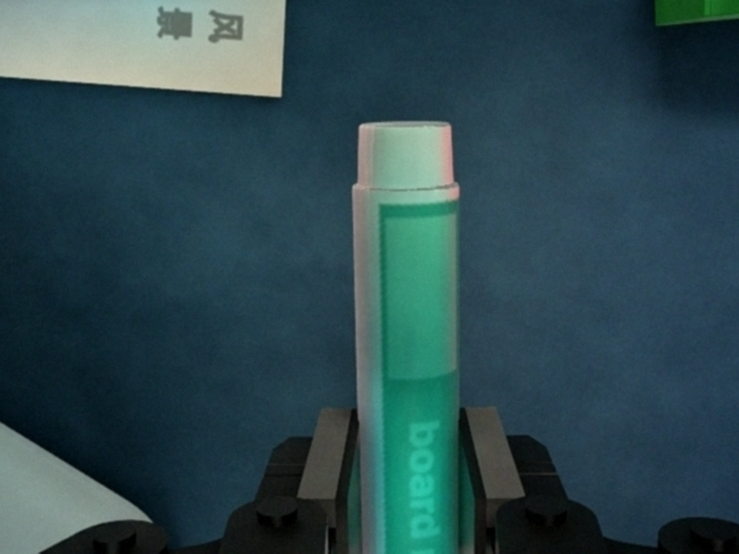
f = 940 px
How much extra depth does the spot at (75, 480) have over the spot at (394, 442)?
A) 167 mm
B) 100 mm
B)
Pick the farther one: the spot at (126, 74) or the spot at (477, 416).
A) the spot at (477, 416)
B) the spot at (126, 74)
B)
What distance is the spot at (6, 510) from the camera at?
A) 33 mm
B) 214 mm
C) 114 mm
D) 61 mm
B)
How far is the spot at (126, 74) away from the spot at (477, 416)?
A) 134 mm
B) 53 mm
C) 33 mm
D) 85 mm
A)
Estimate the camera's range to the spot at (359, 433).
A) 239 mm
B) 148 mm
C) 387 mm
B)
